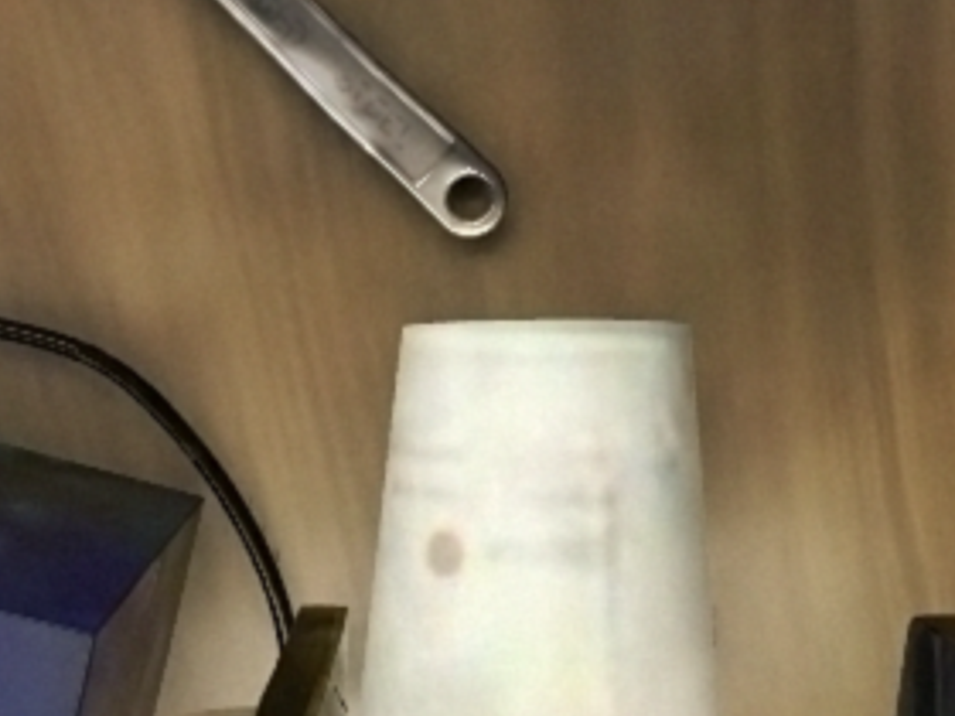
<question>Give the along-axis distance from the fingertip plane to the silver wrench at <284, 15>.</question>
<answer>approx. 3.3 in</answer>
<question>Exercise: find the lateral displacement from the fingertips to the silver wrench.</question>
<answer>2.3 in left</answer>
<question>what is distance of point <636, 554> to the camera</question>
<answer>approx. 7.4 in</answer>
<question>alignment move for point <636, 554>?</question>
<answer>0.3 in right, 0.2 in up</answer>
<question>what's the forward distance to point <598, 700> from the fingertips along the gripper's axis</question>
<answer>approx. 0.4 in</answer>
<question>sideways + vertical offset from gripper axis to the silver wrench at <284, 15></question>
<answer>2.3 in left, 4.0 in up</answer>
